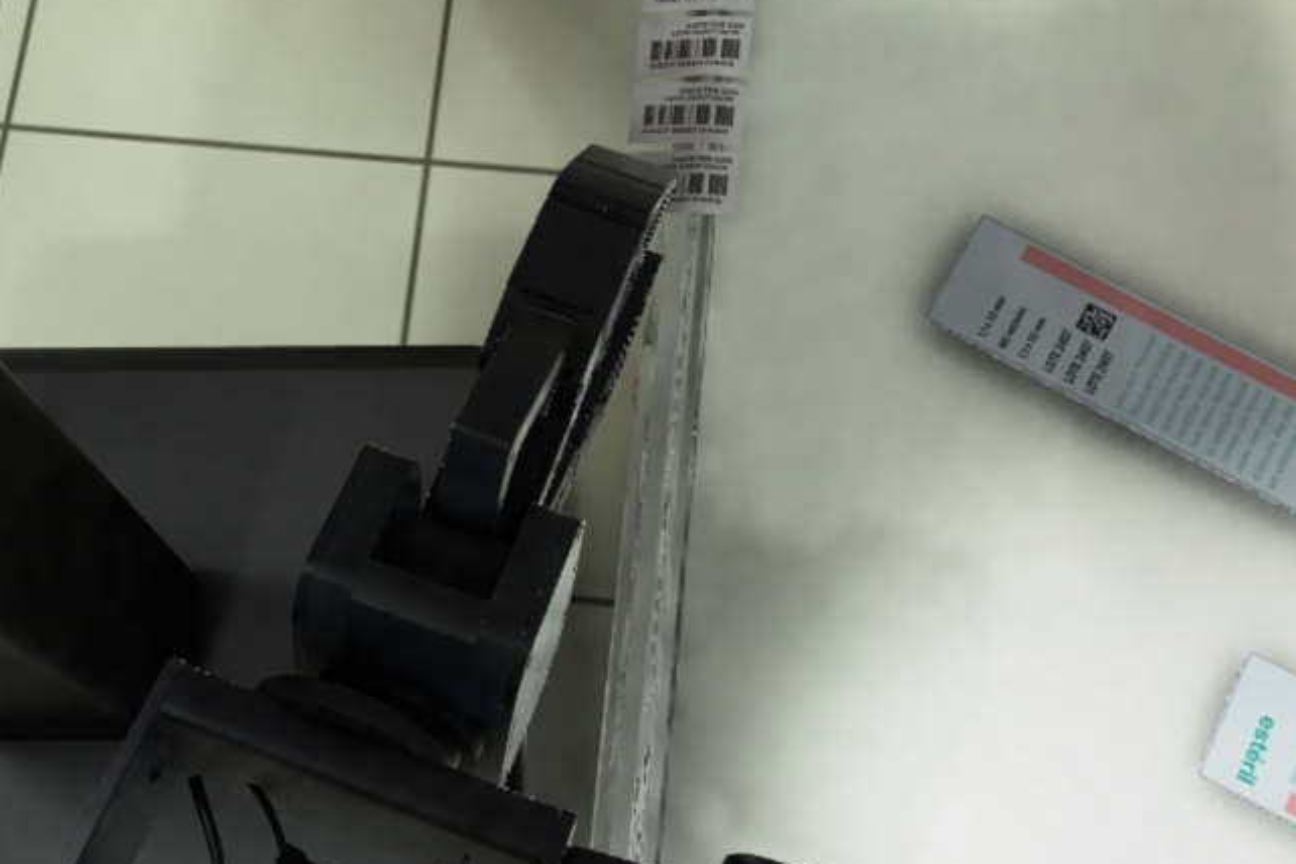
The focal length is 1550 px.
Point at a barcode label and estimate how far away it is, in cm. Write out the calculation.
Pixel: (717, 47)
Endpoints: (638, 48), (748, 45)
Apparent size = √((748 − 638)² + (48 − 45)²) = 110 px
Actual size ≈ 3.3 cm
Distance = focal length × actual size ÷ apparent size = 1550 × 3.3 ÷ 110 = 46.5 cm
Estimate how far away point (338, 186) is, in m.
1.671
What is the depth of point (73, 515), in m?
0.976
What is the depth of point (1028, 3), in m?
0.467
